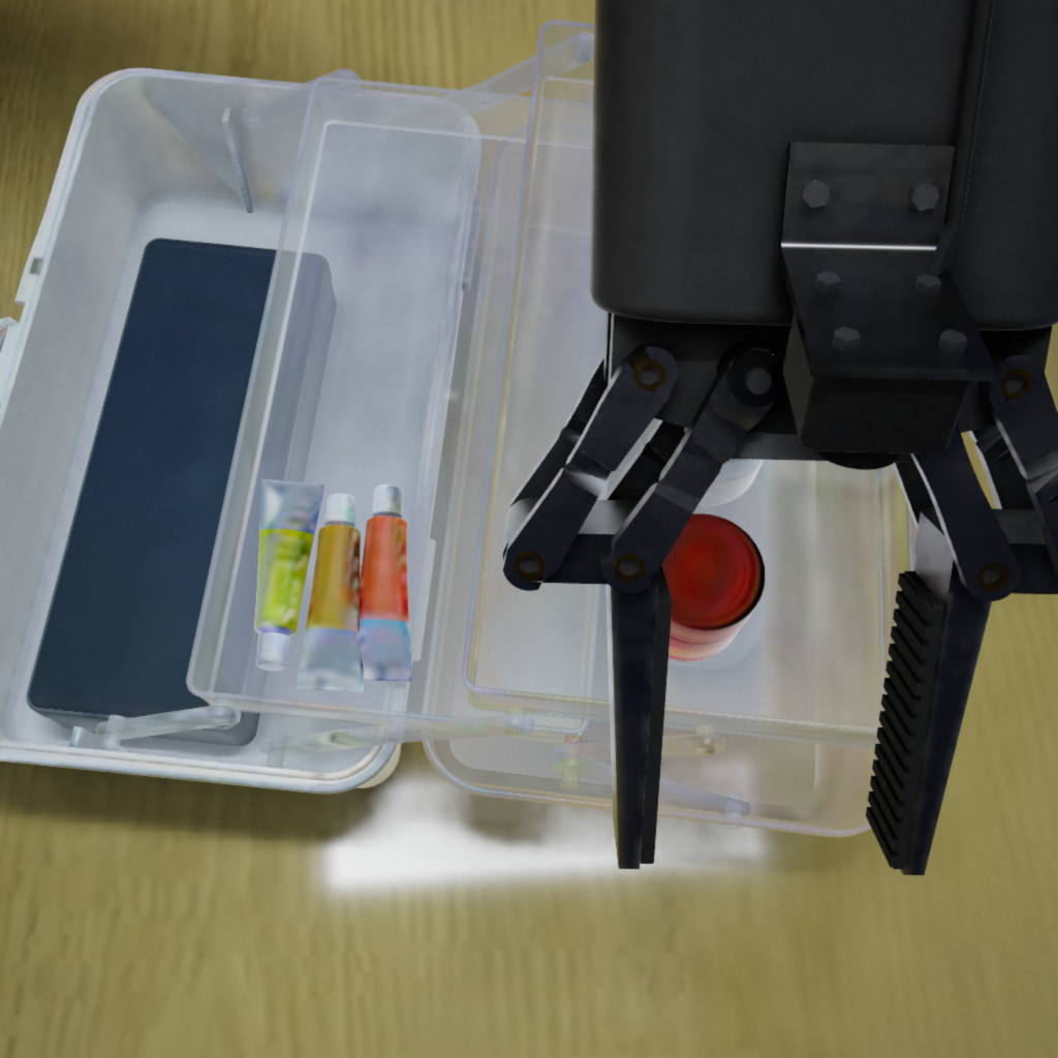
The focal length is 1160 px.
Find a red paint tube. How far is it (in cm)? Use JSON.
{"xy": [377, 578], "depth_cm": 36.6}
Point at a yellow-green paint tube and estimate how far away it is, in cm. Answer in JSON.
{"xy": [287, 580], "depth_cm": 36.3}
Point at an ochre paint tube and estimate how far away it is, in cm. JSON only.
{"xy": [341, 660], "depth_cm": 35.9}
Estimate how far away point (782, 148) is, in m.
0.19
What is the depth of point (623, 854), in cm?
25.2
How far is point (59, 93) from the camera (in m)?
0.53
